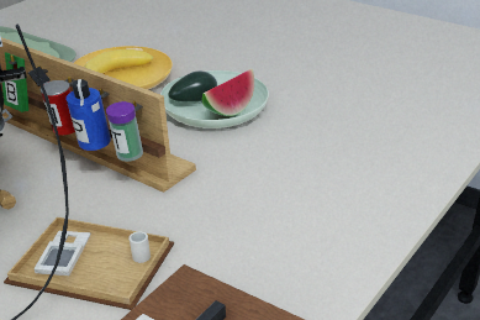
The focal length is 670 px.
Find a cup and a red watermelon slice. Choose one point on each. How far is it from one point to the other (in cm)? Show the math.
Cup: at (140, 245), depth ≈ 86.7 cm
Red watermelon slice: at (219, 98), depth ≈ 115.4 cm
Difference in the image plane ≈ 26.1 cm
Depth difference = 115.4 − 86.7 = 28.7 cm
Total distance = √(difference in the image plane² + depth difference²) = √(26.1² + 28.7²) = 38.8 cm
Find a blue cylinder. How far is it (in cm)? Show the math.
Position in the image: (75, 98)
Edges: (71, 107), (88, 87)
Span in pixels = √((88 − 71)² + (107 − 87)²) = 26 px
True span ≈ 3.7 cm
Depth = focal length × true span / span in pixels = 670 × 3.7 / 26 = 95.3 cm
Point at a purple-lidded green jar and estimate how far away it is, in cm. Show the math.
Position in the image: (124, 115)
Edges: (123, 101), (125, 160)
Span in pixels = √((125 − 123)² + (160 − 101)²) = 59 px
True span ≈ 8.3 cm
Depth = focal length × true span / span in pixels = 670 × 8.3 / 59 = 94.3 cm
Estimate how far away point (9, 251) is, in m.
0.911
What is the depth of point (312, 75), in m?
1.330
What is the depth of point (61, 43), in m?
1.455
